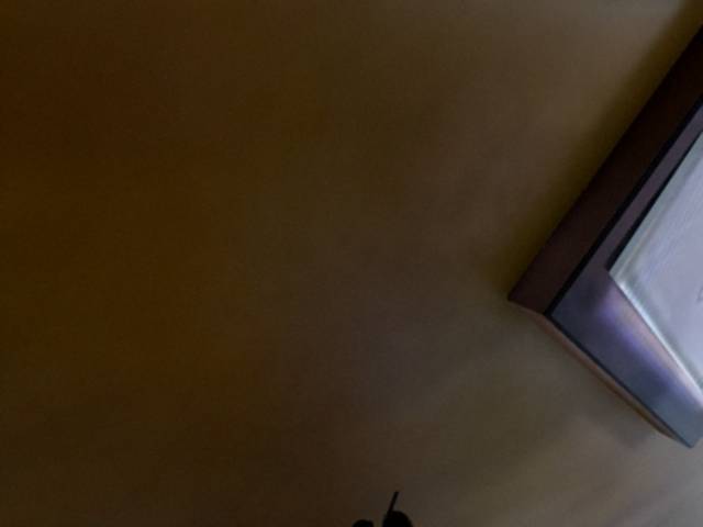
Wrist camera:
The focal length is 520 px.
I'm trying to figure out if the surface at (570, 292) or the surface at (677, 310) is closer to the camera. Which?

The surface at (570, 292), I think.

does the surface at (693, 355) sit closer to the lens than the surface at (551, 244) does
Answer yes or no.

no

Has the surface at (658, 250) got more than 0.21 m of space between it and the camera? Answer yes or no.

no

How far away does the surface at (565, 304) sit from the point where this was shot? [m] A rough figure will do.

The camera is 0.12 m from the surface at (565, 304).

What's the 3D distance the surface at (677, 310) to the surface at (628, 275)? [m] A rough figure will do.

Around 0.04 m.

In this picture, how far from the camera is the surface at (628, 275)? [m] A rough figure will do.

It's 0.13 m away.

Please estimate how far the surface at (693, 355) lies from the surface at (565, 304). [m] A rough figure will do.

About 0.10 m, straight-line.

